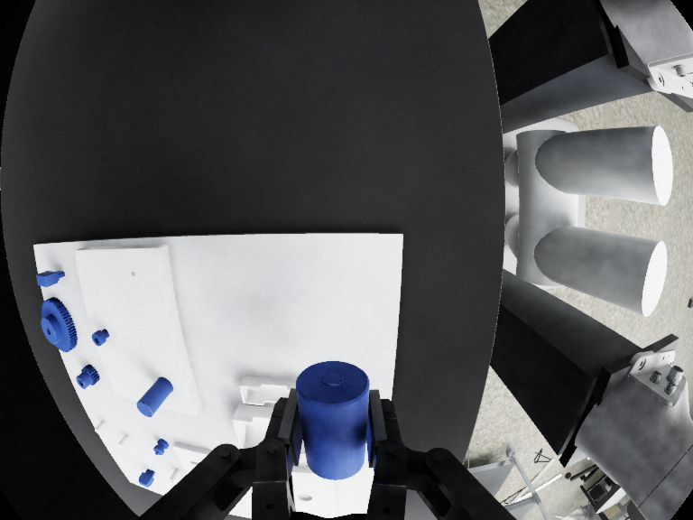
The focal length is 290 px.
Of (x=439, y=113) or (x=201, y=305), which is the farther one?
(x=201, y=305)

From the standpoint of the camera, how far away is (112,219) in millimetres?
183

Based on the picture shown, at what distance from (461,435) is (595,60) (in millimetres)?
424

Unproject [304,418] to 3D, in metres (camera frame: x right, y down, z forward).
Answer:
(-0.018, 0.070, 0.112)

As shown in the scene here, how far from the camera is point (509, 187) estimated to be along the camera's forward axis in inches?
26.04

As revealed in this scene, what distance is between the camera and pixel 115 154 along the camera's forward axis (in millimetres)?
171

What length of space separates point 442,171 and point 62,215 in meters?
0.34

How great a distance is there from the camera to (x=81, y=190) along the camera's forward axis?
6.91 inches

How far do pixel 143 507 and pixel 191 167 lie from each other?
0.62 meters

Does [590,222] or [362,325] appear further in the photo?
[590,222]

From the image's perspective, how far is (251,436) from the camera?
0.21 m

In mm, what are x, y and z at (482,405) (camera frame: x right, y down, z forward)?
(634, 680, 1113)

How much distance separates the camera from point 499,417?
1.14 metres

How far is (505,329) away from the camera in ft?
1.50

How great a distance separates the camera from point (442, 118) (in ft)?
0.56

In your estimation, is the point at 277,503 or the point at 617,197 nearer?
the point at 277,503

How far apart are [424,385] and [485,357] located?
0.06 metres
